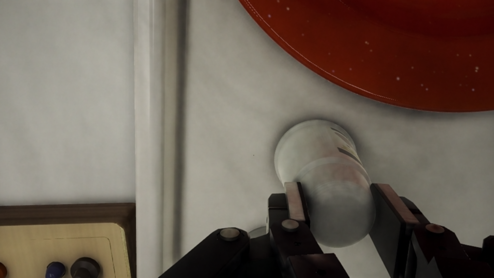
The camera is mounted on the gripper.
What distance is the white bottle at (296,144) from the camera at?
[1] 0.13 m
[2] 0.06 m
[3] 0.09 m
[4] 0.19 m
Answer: [4] 0.19 m
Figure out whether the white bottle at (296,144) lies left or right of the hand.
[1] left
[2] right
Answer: [1] left
